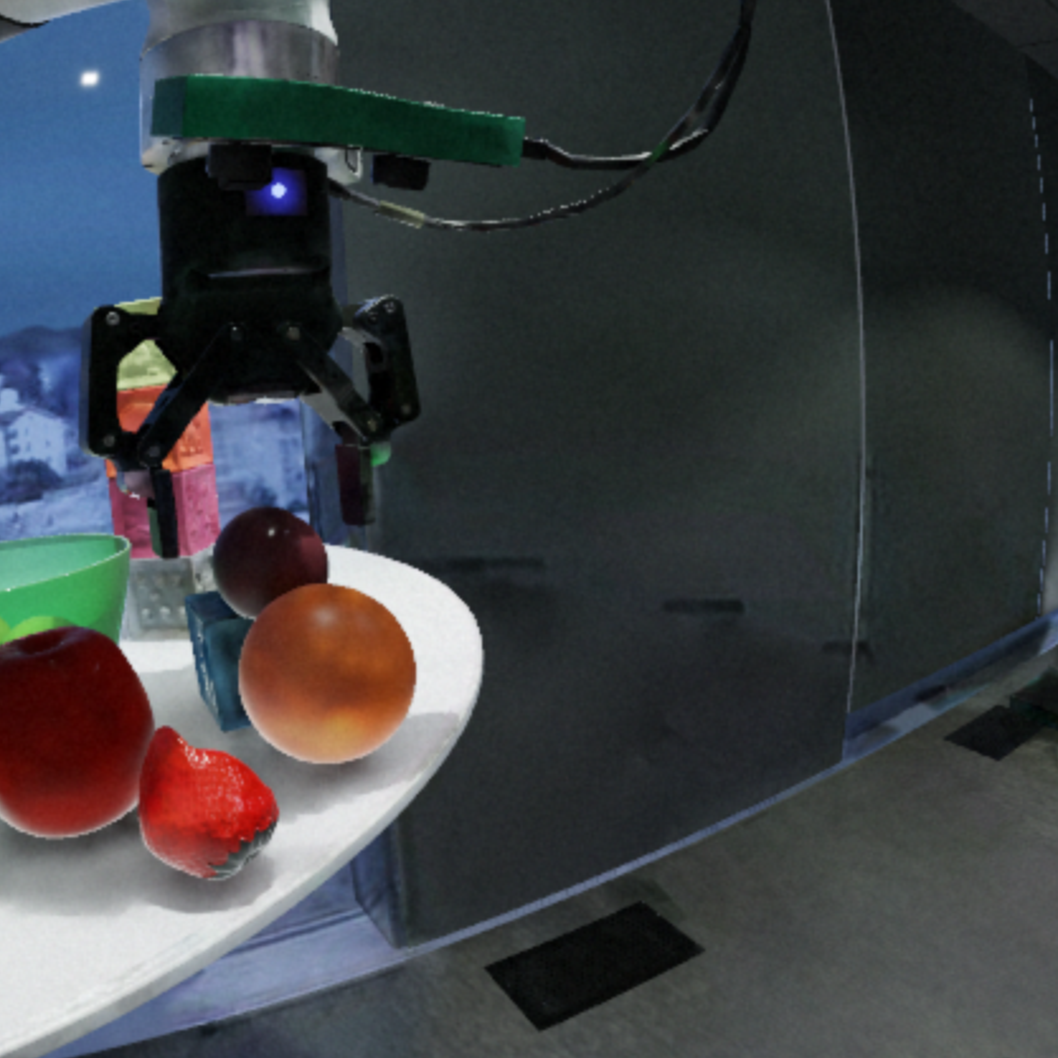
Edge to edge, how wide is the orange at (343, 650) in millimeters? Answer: 68 mm
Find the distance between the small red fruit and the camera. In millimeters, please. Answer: 233 mm
